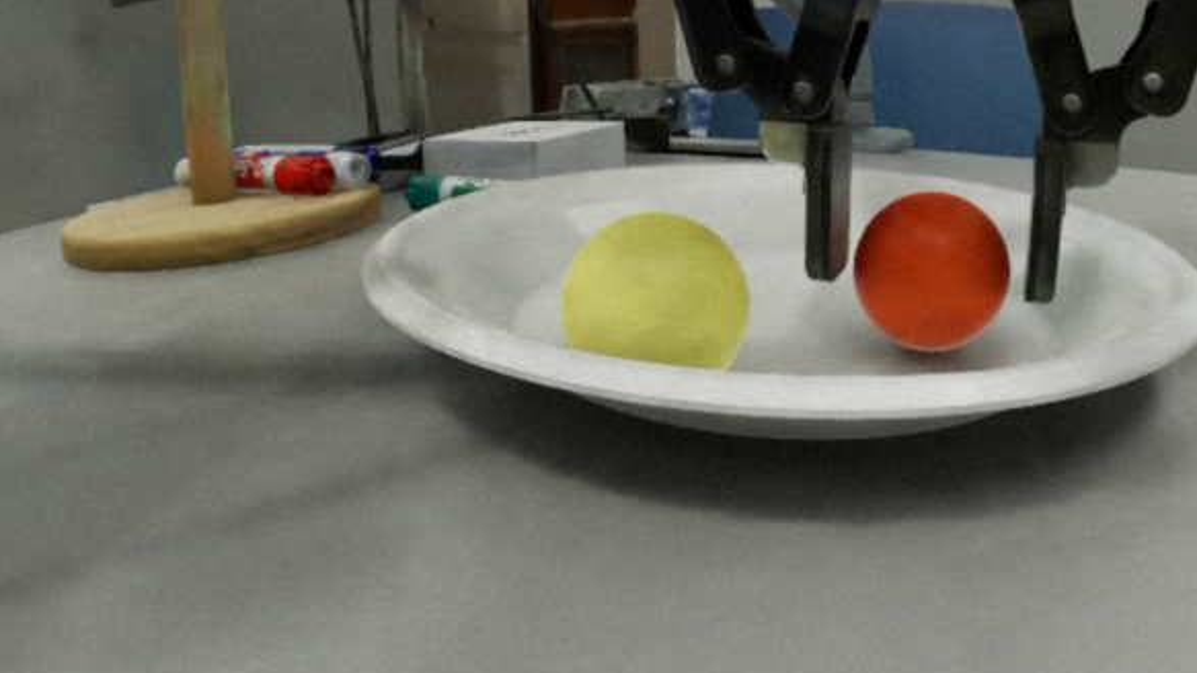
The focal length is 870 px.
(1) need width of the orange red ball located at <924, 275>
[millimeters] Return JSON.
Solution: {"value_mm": 39}
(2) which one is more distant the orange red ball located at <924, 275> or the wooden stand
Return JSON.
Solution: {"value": "wooden stand"}
